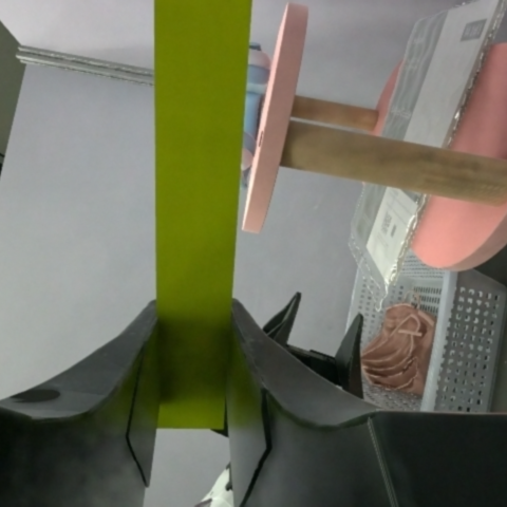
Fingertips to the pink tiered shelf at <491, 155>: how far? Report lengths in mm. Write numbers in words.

two hundred seventy-one millimetres

